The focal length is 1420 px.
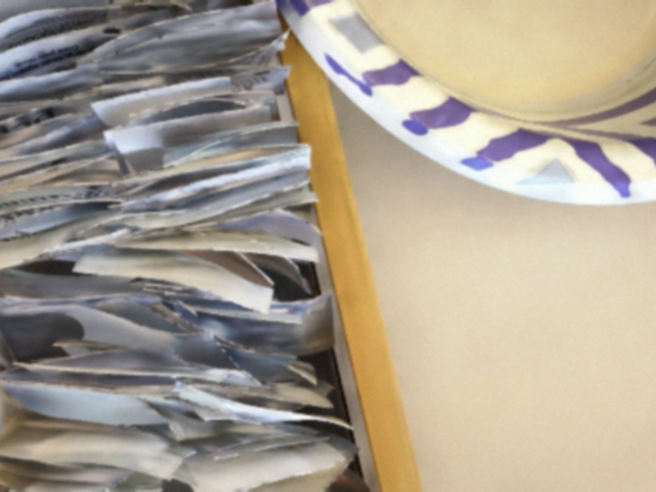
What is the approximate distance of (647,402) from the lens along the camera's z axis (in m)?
0.342

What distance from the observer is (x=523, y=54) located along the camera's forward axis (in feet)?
1.082

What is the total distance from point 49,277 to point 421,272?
3.53 inches

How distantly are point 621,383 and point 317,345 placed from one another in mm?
86

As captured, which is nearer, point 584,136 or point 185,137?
point 185,137

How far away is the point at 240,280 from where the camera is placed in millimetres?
276

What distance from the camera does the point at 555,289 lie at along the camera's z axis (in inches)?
13.50

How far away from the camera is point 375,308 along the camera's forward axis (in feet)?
0.915

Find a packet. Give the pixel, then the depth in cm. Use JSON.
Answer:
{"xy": [217, 200], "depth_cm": 27.0}

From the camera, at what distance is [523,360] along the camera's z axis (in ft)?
1.120

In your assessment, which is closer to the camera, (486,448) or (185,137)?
(185,137)

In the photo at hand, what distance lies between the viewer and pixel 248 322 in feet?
0.924

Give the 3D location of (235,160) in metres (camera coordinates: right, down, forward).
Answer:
(-0.018, -0.017, 0.281)

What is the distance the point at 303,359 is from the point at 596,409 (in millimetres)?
75

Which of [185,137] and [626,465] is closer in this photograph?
[185,137]

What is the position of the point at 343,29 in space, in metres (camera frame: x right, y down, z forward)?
(0.003, -0.042, 0.278)

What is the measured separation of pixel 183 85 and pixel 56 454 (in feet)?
0.245

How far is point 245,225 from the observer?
0.291 m
